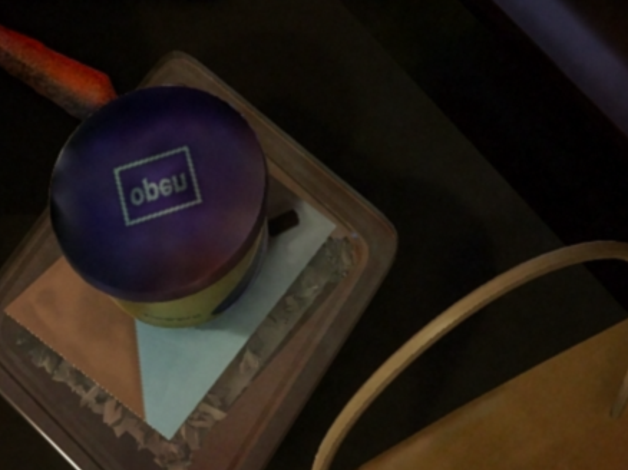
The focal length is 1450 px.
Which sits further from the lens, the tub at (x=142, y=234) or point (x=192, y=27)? point (x=192, y=27)
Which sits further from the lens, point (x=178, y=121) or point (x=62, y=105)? point (x=62, y=105)
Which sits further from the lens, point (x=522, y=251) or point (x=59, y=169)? point (x=522, y=251)
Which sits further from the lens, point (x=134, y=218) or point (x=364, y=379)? point (x=364, y=379)
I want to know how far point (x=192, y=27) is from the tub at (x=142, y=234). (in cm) 22.7
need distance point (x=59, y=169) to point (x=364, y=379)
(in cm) 18.1
